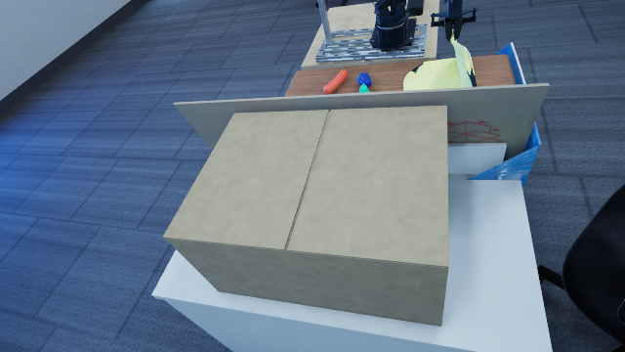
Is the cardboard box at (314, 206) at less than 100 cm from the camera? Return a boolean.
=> true
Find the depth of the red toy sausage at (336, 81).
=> around 105.9 cm
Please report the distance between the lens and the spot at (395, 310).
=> around 65.2 cm
